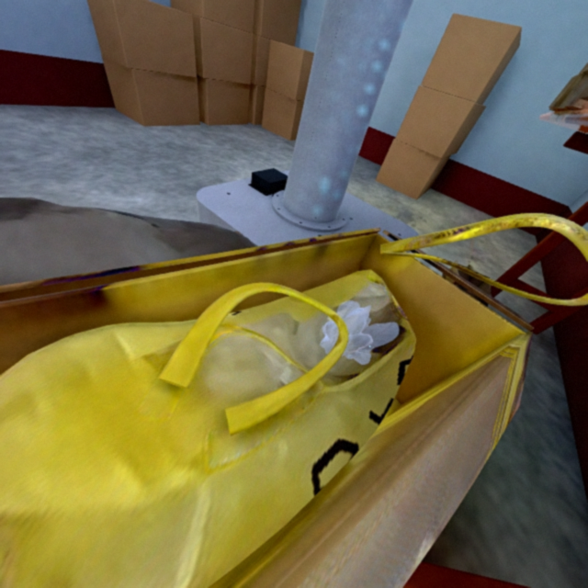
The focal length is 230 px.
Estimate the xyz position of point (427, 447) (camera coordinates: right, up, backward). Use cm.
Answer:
(6.2, -7.1, -10.7)

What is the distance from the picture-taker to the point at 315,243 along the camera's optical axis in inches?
9.04

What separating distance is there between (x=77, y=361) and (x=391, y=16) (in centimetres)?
66.7

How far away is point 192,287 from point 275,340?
0.072 meters

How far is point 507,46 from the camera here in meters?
1.376

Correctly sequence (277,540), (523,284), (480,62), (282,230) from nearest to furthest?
(277,540) < (282,230) < (523,284) < (480,62)

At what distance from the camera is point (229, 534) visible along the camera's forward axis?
91 mm

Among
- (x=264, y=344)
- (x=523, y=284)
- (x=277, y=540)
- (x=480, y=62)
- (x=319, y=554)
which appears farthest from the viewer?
(x=480, y=62)

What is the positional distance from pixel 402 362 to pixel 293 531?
0.125 metres

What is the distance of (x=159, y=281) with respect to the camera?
0.481ft

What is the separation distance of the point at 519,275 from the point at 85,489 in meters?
1.442

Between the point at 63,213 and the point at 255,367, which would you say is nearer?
the point at 255,367

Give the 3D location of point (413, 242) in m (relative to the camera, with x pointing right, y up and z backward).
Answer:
(0.121, 0.052, -0.234)

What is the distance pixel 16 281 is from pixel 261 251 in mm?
224

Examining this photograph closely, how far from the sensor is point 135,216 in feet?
1.023

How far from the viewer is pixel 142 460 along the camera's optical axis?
0.095 m

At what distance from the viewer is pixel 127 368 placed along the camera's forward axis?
11.6 centimetres

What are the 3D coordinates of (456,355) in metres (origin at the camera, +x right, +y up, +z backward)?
(0.164, -0.062, -0.235)

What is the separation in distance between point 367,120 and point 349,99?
0.077 metres

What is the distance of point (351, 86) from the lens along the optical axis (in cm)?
47.4

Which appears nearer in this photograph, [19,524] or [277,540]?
[19,524]

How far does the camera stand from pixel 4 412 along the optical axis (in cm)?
9.4

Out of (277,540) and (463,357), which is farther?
(463,357)
